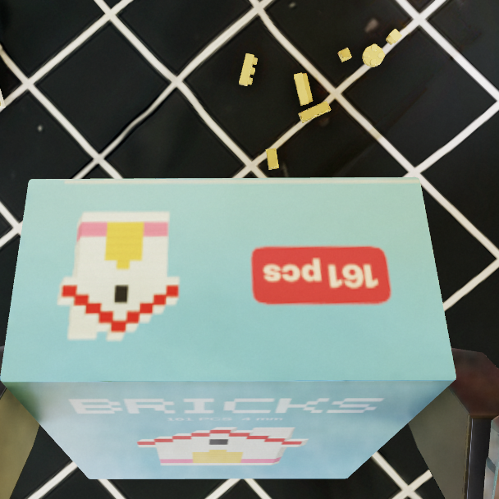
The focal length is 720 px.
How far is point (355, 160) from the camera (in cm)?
27.5
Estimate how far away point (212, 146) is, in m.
0.280
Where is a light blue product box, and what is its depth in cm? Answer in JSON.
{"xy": [270, 356], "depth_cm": 12.5}
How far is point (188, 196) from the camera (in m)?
0.141
